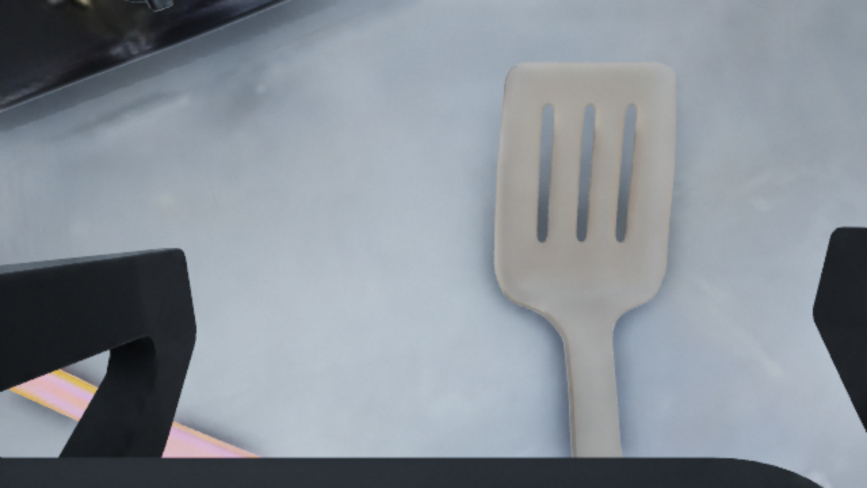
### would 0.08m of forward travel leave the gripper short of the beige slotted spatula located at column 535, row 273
Yep.

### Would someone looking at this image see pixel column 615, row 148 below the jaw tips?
Nope.

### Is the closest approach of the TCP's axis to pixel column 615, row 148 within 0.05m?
Nope.

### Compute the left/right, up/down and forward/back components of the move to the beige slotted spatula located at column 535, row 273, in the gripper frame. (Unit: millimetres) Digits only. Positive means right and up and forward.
[35, -95, 193]

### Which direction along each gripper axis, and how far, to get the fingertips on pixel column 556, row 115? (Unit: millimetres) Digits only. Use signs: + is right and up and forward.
[40, -27, 203]

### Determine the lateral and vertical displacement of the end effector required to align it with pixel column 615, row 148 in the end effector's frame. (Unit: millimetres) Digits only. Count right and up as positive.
[66, -41]

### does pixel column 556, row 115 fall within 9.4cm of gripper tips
Nope.

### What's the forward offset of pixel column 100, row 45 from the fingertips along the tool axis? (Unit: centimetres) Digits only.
23.7

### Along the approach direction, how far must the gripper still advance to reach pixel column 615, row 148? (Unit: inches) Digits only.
7.9

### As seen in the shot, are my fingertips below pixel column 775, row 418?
Nope.

